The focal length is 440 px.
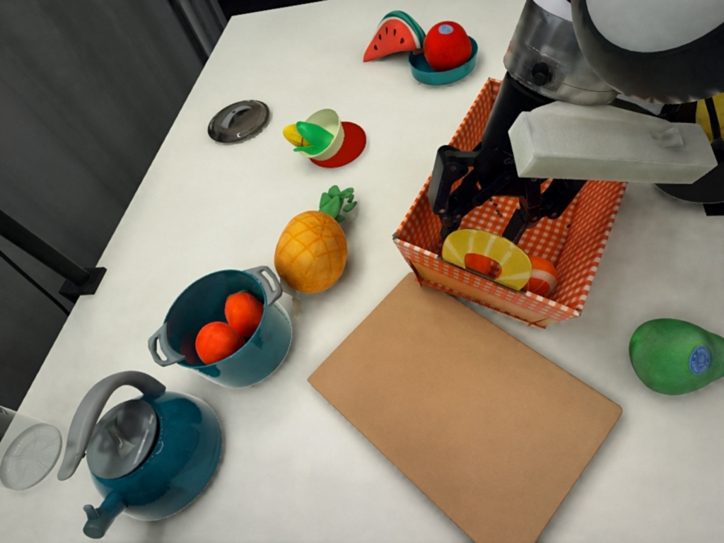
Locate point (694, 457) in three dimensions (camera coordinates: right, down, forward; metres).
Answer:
(0.283, 0.159, 0.378)

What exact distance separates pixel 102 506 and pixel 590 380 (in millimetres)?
462

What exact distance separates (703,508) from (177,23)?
6.900ft

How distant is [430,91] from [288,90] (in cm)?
26.8

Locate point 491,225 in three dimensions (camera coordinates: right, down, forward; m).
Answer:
(0.155, -0.055, 0.531)

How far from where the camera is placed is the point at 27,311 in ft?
3.444

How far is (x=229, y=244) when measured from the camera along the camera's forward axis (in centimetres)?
63.4

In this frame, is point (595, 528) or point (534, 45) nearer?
point (534, 45)

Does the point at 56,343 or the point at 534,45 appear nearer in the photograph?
the point at 534,45

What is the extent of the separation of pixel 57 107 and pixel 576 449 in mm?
1461

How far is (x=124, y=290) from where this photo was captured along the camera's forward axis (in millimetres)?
626

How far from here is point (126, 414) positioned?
0.425m

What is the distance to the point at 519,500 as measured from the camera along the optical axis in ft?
1.218

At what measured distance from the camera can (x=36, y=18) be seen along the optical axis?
3.748 feet

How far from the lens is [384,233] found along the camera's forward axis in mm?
585

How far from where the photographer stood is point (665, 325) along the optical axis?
388 mm

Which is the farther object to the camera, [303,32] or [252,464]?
[303,32]
